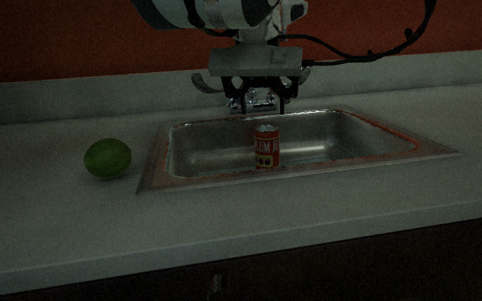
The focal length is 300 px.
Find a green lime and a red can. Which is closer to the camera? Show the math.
Green lime: pixel (111, 157), depth ≈ 41.0 cm
Red can: pixel (263, 150), depth ≈ 64.8 cm
Compare the depths: 41.0 < 64.8
Answer: green lime
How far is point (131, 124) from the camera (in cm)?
71.5
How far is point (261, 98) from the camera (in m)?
0.873
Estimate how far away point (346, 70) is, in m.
0.888
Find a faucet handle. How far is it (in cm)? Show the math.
Position in the image: (195, 79)
Endpoints: (191, 76), (217, 93)
Size in the image = √((217 - 191)² + (93 - 76)²) = 31 px
Actual size ≈ 7.5 cm
Depth = focal length · actual size / size in the image = 300 · 7.5 / 31 = 72.6 cm
